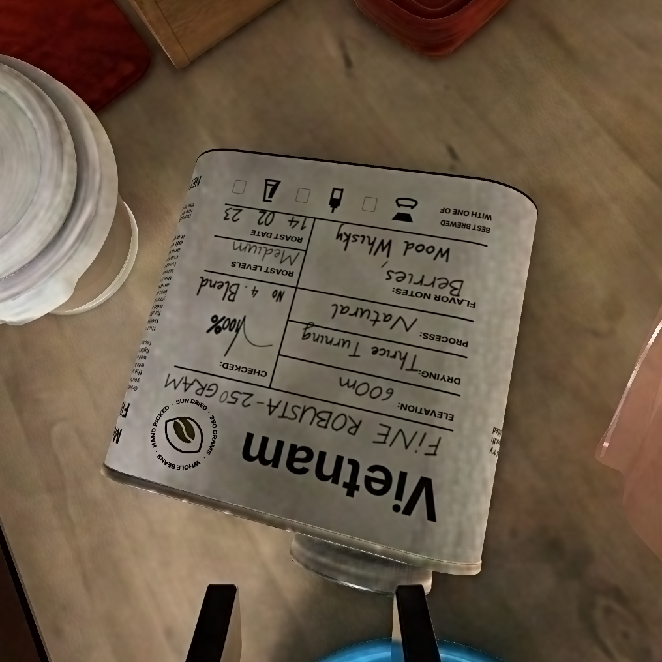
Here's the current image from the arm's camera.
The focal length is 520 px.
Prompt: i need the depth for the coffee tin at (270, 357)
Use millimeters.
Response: 148 millimeters

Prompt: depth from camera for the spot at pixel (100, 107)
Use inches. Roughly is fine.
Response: 10 inches

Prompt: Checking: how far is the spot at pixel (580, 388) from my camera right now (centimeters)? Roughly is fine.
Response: 19 centimeters

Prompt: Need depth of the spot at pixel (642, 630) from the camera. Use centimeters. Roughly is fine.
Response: 17 centimeters

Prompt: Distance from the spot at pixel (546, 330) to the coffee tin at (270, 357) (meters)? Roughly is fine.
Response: 0.11 meters

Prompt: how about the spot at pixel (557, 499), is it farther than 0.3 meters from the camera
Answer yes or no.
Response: No

